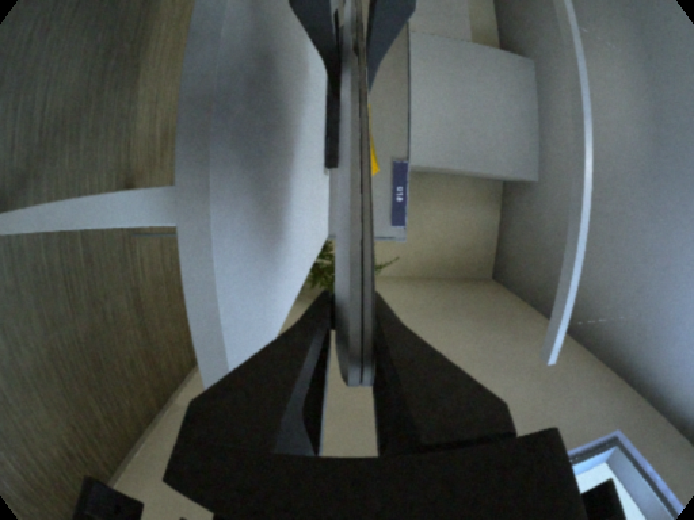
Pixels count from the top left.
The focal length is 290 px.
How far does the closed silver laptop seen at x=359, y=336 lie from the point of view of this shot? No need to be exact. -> 0.08 m
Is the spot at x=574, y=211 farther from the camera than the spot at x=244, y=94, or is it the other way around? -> the spot at x=574, y=211
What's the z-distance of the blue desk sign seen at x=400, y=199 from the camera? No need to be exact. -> 0.94 m
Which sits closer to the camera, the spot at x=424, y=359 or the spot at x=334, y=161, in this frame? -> the spot at x=424, y=359
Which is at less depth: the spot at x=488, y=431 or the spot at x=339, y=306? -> the spot at x=488, y=431
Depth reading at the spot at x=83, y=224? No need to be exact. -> 0.30 m
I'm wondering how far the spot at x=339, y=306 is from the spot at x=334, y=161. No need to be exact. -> 0.77 m
